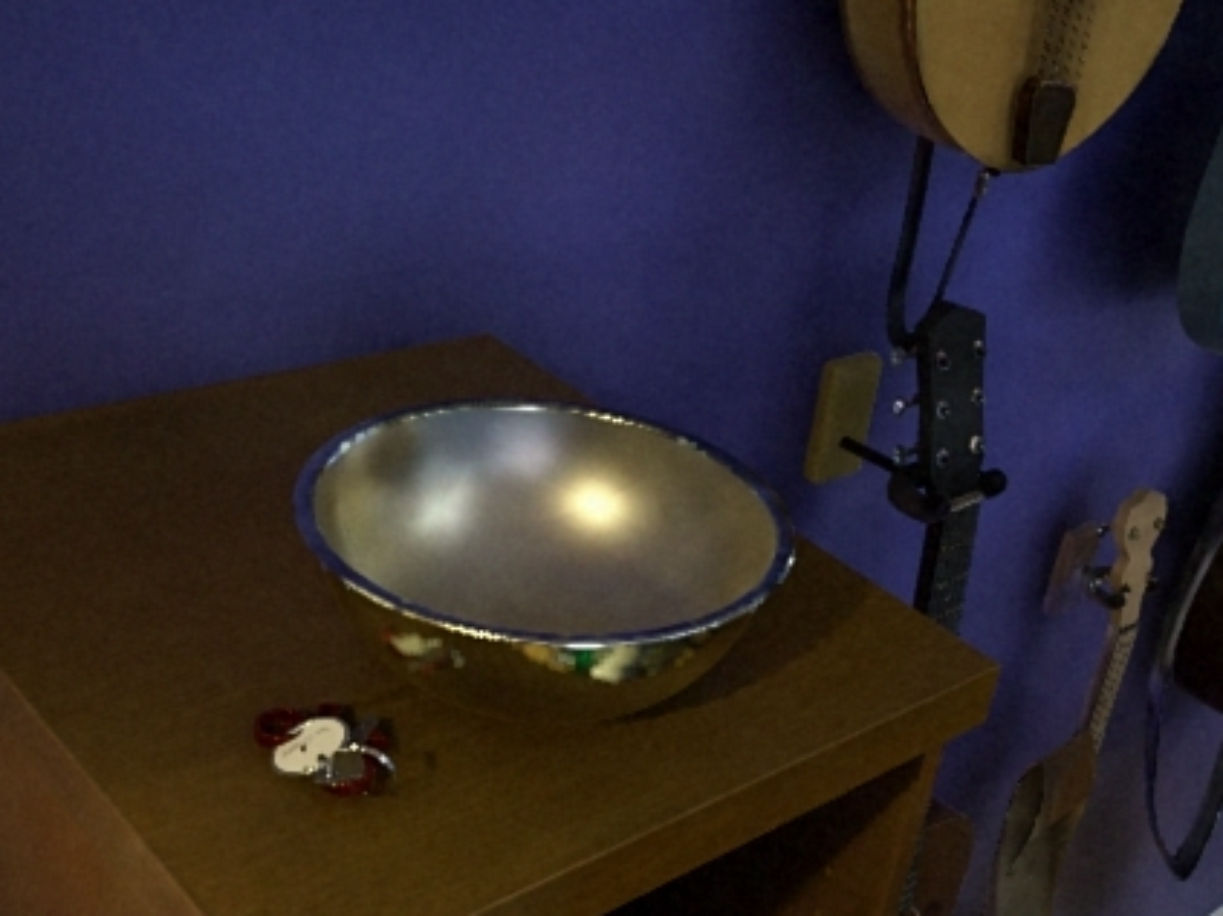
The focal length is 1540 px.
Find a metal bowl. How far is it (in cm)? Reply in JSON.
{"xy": [602, 562], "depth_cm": 70.7}
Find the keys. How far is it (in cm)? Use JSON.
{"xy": [342, 772], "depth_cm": 56.6}
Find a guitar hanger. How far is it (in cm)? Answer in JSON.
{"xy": [857, 397], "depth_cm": 121.5}
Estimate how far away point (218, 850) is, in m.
0.536
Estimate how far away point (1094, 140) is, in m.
1.303
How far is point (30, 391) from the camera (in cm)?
77.0
